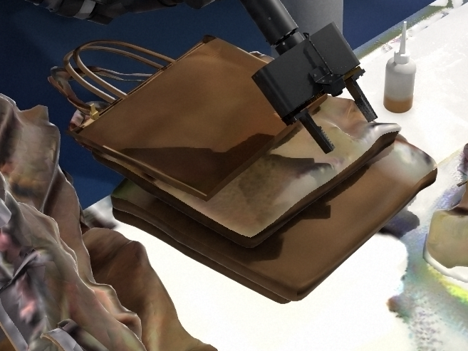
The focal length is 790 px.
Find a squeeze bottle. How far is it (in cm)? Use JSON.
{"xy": [396, 75], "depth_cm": 143.7}
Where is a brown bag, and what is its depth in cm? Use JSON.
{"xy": [208, 109], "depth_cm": 127.1}
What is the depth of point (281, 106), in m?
1.114
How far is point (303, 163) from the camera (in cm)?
120.5
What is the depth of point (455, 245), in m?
1.212
